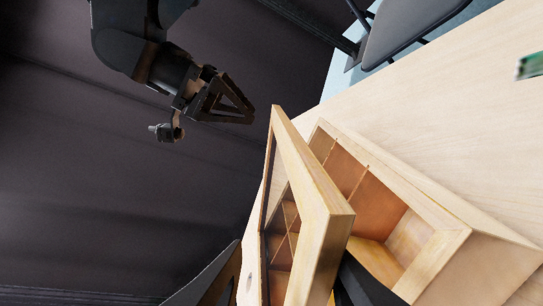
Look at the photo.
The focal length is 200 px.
Does point <481, 214> lie closer than 0.2 metres to the tips of the claw? (Y/N)
=> Y
